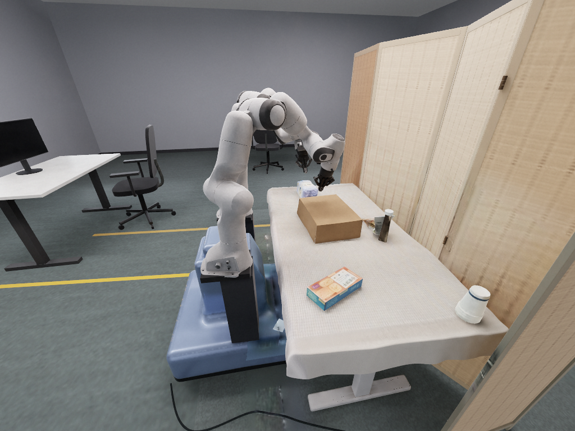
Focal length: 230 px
### The orange biscuit box at (346, 285) further away than point (423, 110)? (Y/N)
N

### Say the depth of the white bottle at (472, 307). Round it. Tell me briefly.
Close to 0.8 m.

### Is point (386, 187) further away from the camera than the brown cardboard box at (330, 223)? (Y/N)
Y

